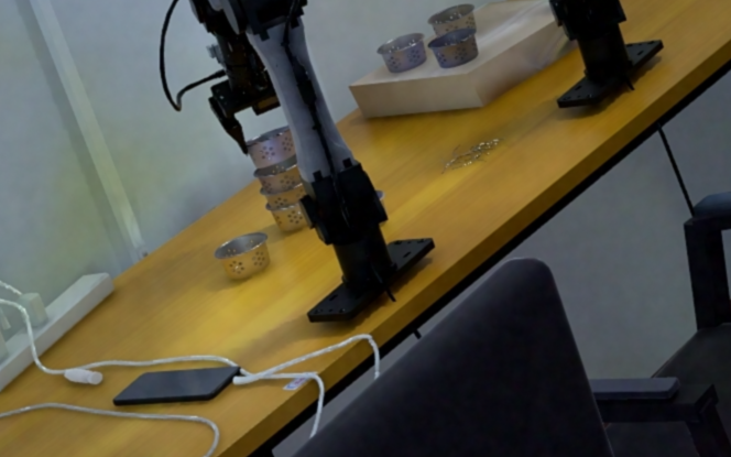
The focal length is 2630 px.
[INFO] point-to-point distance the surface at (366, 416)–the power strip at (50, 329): 1.23 m
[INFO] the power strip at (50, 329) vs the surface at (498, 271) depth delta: 0.95 m
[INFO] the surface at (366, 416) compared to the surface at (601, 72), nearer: the surface at (366, 416)
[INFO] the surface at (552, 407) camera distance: 2.49 m
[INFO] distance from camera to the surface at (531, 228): 3.42 m
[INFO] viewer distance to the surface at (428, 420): 2.34 m
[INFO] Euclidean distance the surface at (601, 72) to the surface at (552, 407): 1.22 m
